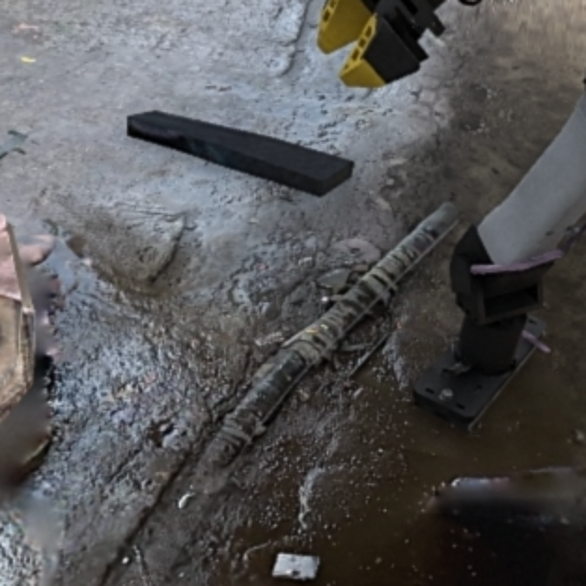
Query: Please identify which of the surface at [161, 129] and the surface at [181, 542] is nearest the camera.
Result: Of the two, the surface at [161, 129] and the surface at [181, 542], the one nearest the camera is the surface at [181, 542].
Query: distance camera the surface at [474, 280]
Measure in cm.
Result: From where the picture was taken, the surface at [474, 280] is about 94.4 cm away.
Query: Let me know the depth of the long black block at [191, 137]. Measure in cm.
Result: Looking through the camera, the long black block at [191, 137] is about 131.6 cm away.
